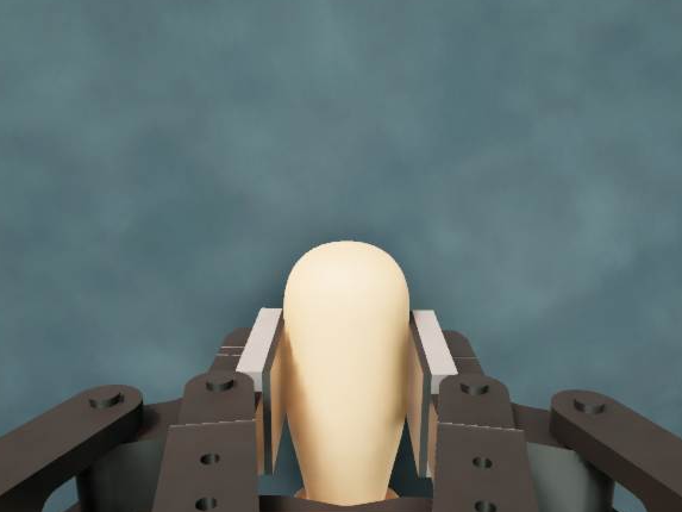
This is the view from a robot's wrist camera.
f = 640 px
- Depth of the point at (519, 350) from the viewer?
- About 17.8 centimetres from the camera.
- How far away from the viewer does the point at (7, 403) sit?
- Somewhere near 16.5 centimetres.
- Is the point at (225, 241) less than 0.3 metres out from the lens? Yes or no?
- Yes.
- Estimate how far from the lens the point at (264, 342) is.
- It's roughly 13.3 centimetres from the lens.
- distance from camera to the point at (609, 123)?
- 17.3 centimetres or so.
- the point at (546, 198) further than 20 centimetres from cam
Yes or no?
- No.
